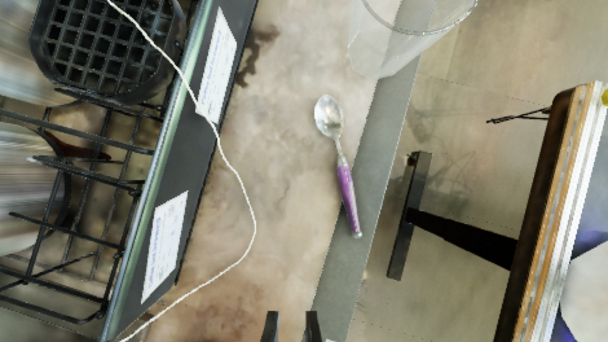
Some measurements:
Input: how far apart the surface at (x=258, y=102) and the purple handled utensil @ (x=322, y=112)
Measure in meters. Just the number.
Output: 0.079
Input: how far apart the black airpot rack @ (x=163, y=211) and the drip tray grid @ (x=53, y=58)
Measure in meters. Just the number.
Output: 0.144
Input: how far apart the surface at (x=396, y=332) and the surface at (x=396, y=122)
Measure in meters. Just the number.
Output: 1.207
